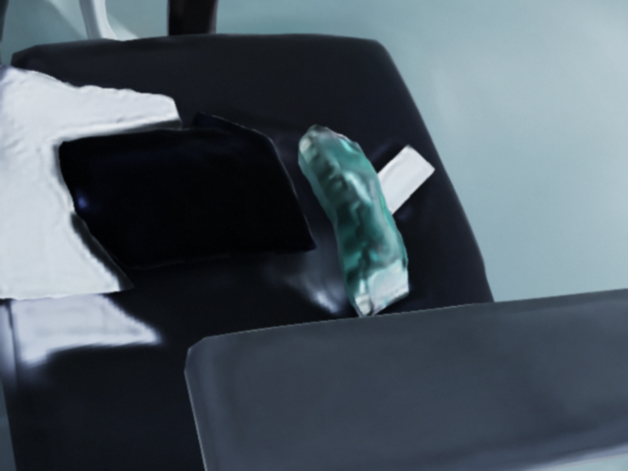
Who is nearer to the camera, the black cloth located at [169, 176] or the spot at pixel [315, 324]? Reply in plain English.
The closer one is the spot at pixel [315, 324].

What's the range from the camera to the green packet located at [368, 271]? Reply in plain English.
About 56.7 centimeters from the camera.

Is it more than 100 centimeters from the camera to the small white block located at [393, 184]? (yes/no)
No.

Could you estimate how far the spot at pixel [274, 214] is from the camera? Reply in plain English.
I'd estimate 58.8 centimeters.

Is the spot at pixel [406, 198] nearer the camera than the spot at pixel [373, 462], or is it the reverse? Reply in plain English.
Pretty sure it's the spot at pixel [373, 462].

Which sits further from the lens, the spot at pixel [366, 62] or the spot at pixel [282, 430]? Reply in plain English.
The spot at pixel [366, 62], I'd say.

depth from camera for the spot at pixel [153, 423]
Reply in plain English.
I'd say 51.8 centimeters.

In three-dimensional space, how far apart are the small white block located at [393, 184] and the black cloth located at [169, 176]? Reply in plain English.
23.1 centimeters or so.

